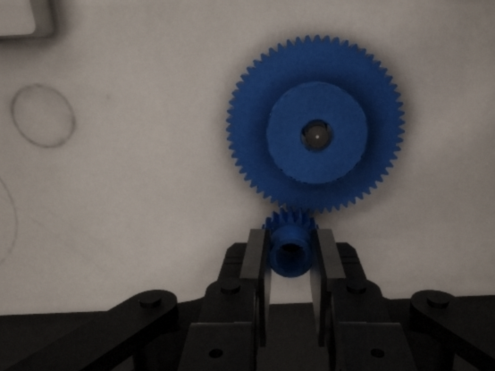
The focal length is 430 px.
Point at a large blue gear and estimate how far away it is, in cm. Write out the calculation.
Pixel: (356, 91)
Endpoints: (230, 124), (403, 124)
Size in pixels = 403 - 230 = 173 px
True size ≈ 6.0 cm
Depth = focal length · true size / size in pixels = 430 · 6.0 / 173 = 14.9 cm
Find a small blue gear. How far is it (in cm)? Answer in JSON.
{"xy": [284, 233], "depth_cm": 14.5}
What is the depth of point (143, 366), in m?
0.100
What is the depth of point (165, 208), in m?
0.172
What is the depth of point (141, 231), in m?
0.175
